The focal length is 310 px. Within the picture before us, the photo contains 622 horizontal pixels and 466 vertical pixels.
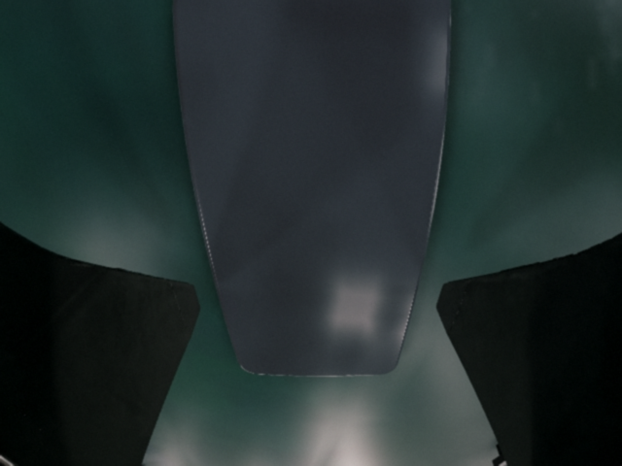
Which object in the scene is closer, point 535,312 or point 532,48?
point 535,312

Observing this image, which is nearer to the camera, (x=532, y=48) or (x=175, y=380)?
(x=532, y=48)

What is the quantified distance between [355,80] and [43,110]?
0.381 feet

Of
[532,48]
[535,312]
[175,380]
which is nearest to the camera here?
[535,312]

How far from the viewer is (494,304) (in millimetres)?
69

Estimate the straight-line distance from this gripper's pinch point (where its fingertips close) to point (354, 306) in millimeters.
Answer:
26

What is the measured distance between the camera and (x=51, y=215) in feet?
0.340

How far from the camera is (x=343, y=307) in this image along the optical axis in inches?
4.62

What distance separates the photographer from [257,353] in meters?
0.131

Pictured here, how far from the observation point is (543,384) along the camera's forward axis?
0.153ft

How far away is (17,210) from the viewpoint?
101 mm

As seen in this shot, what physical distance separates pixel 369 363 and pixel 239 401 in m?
0.089

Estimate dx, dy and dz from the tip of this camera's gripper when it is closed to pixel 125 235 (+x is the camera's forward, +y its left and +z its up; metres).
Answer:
(0.010, 0.077, 0.015)

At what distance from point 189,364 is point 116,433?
109 mm

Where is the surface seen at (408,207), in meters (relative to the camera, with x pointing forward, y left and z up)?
(0.097, -0.032, 0.008)

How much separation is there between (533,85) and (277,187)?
99 millimetres

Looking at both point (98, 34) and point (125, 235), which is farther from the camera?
point (125, 235)

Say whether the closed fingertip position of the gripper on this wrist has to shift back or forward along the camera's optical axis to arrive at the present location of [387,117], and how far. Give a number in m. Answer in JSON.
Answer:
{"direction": "back", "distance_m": 0.017}

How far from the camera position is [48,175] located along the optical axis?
0.095 meters

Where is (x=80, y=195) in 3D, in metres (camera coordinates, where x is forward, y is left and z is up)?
(0.100, 0.093, 0.015)

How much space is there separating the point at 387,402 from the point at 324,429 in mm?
54

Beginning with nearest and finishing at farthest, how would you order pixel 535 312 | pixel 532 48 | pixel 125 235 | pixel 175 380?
pixel 535 312 < pixel 532 48 < pixel 125 235 < pixel 175 380

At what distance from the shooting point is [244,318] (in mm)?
120

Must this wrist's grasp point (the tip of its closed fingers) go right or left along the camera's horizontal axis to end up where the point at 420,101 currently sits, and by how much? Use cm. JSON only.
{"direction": "right", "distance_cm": 2.9}

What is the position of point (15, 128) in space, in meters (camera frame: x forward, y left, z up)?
(0.083, 0.125, 0.044)

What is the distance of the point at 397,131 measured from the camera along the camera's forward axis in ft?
0.277

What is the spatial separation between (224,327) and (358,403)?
10.0 cm
